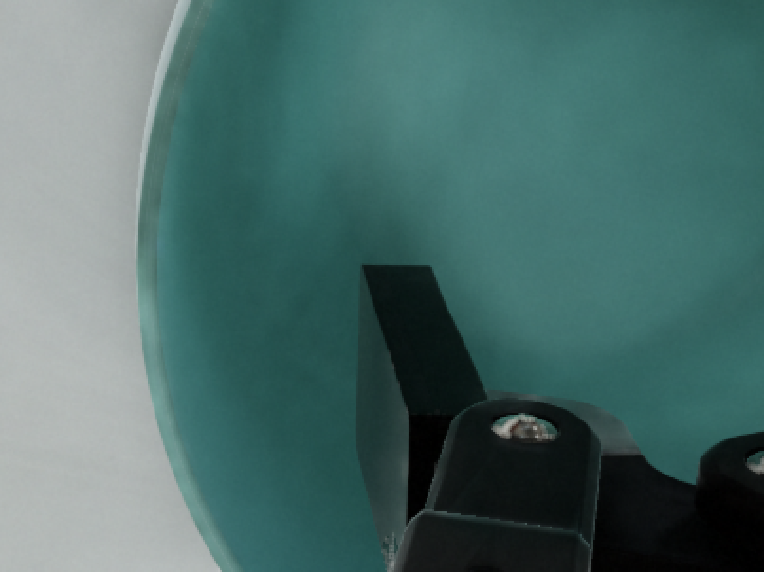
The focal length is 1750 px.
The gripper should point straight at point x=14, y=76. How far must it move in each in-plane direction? left by 0.9 in; up by 0.2 in
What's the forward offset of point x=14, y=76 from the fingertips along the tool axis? about 3.6 in
